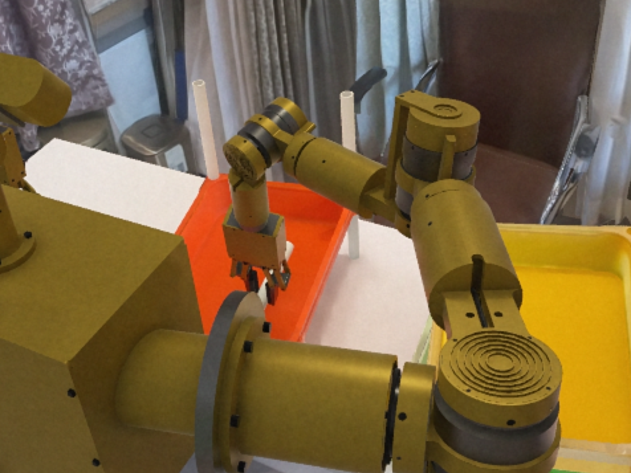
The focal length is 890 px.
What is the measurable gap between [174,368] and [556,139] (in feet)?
6.17

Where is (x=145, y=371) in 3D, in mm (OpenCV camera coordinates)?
(-146, 116, 758)

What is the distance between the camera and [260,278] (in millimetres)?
1596

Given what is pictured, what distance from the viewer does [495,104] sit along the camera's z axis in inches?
98.49

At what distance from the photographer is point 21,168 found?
4.727 ft

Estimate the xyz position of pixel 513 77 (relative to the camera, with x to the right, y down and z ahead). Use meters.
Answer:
(0.529, -0.426, 2.431)

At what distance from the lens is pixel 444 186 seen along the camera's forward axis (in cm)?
89.4

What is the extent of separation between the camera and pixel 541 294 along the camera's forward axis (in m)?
1.44

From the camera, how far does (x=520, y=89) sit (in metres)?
2.43

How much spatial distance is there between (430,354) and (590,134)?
1042 mm

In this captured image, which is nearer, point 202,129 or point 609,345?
point 609,345

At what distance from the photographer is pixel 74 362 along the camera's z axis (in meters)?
0.70

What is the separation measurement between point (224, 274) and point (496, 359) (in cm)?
94.9

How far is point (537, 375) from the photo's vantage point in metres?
0.70

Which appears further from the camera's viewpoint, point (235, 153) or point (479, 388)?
point (235, 153)

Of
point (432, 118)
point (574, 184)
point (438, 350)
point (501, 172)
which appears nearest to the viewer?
point (432, 118)

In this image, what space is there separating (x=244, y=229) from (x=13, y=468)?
505 millimetres
